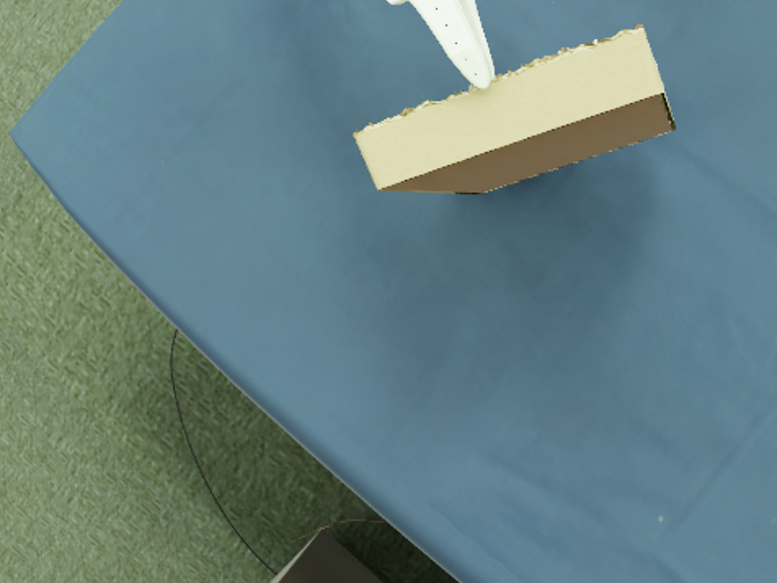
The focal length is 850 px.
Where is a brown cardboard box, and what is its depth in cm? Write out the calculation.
Position in the image: (498, 123)
Opposite edges: (369, 171), (659, 75)
Size in pixels = √((659 − 369)² + (171 − 75)²) = 305 px
Physical size ≈ 16.3 cm
Distance = focal length × physical size / size in pixels = 850 × 16.3 / 305 = 45.4 cm
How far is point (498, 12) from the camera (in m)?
0.707
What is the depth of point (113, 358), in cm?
145.2
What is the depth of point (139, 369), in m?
1.447
